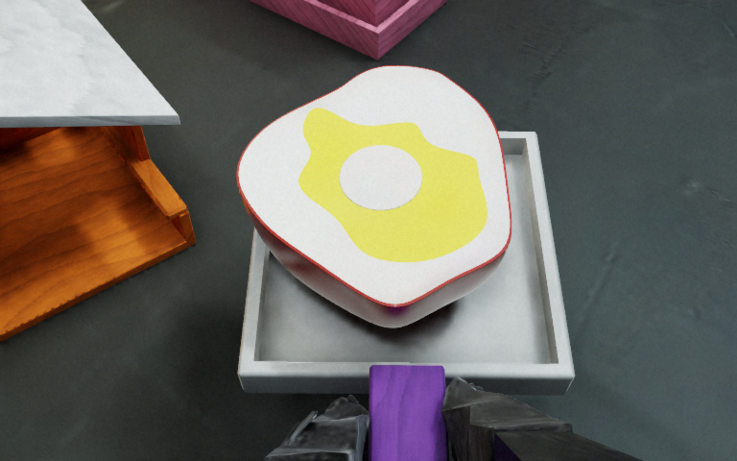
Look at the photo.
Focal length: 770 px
Relative to the camera, the pink wooden box located at (x=365, y=36) sits at a depth of 27.9 centimeters.
Relative to the camera, the halved apple located at (x=427, y=196) sits at a depth of 14.6 centimeters.
Relative to the camera, the surface at (x=325, y=166) sits at a depth of 15.0 centimeters.
Relative to the camera, the surface at (x=362, y=306) sits at a depth of 13.8 centimeters.
Relative to the camera, the surface at (x=588, y=271) sits at a depth of 22.3 centimeters.
Relative to the camera, the surface at (x=580, y=257) sits at a depth of 22.6 centimeters.
From where the picture was taken, the surface at (x=206, y=419) is about 19.1 centimeters away.
Judging by eye, the surface at (x=362, y=144) is 15.3 centimeters from the camera.
